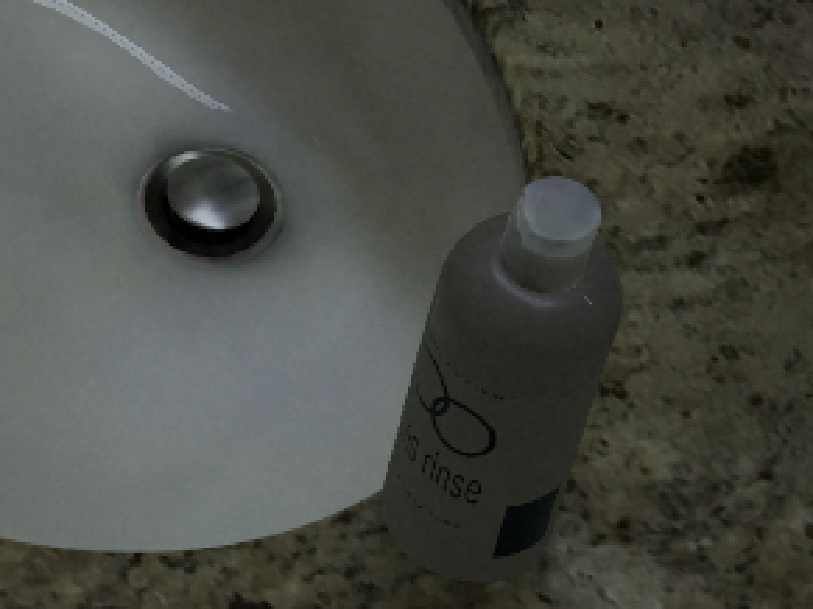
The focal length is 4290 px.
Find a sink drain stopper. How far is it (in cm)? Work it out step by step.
Location: (194, 188)
Opposite edges: (179, 228), (239, 167)
Size in pixels = sqrt((239 - 179)**2 + (228 - 167)**2) = 86 px
Actual size ~ 3.5 cm
Distance from the camera = focal length * actual size / size in pixels = 4290 * 3.5 / 86 = 174.6 cm
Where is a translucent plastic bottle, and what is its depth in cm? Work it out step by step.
Location: (523, 437)
Opposite edges: (413, 374), (583, 429)
Size in pixels = sqrt((583 - 413)**2 + (429 - 374)**2) = 179 px
Actual size ~ 5.5 cm
Distance from the camera = focal length * actual size / size in pixels = 4290 * 5.5 / 179 = 131.8 cm
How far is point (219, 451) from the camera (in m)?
1.576
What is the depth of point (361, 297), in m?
1.638
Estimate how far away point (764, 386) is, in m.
1.439
